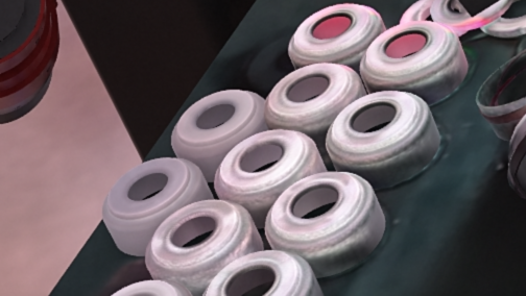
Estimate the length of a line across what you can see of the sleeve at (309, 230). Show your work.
Physical span ~ 6.7 cm
Edges: (271, 247), (377, 200)
Span in pixels = sqrt((377 - 271)**2 + (247 - 200)**2) = 116 px
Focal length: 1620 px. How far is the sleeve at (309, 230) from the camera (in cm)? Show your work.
Depth = focal length * physical span / span in pixels = 1620 * 6.7 / 116 = 93.6 cm
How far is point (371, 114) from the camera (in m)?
1.03
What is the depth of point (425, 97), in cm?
103.5
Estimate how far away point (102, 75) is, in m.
1.44
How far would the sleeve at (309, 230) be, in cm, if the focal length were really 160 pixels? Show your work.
Depth = focal length * physical span / span in pixels = 160 * 6.7 / 116 = 9.2 cm
